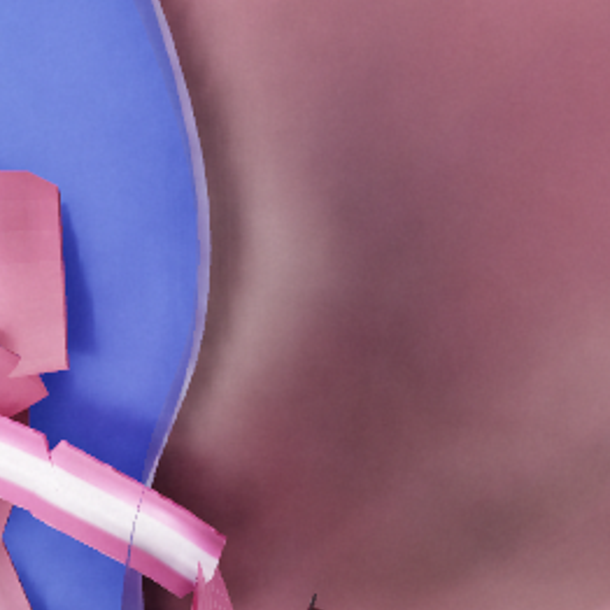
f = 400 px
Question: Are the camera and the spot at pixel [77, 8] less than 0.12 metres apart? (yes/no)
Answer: Yes.

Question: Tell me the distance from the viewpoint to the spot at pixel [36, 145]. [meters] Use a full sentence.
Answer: The z-distance from the camera to the spot at pixel [36, 145] is 0.078 metres.

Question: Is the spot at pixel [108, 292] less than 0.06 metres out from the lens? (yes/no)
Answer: No.

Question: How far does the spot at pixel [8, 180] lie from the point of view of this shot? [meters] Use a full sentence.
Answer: The camera's distance to the spot at pixel [8, 180] comes out to 0.076 metres.

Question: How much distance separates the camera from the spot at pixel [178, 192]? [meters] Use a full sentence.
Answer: The camera sees the spot at pixel [178, 192] at a depth of 0.083 metres.

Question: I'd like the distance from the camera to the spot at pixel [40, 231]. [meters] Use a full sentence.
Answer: The distance from the camera to the spot at pixel [40, 231] is 0.074 metres.

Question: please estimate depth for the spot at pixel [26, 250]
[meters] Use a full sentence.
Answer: The range from the camera to the spot at pixel [26, 250] is 0.072 metres.

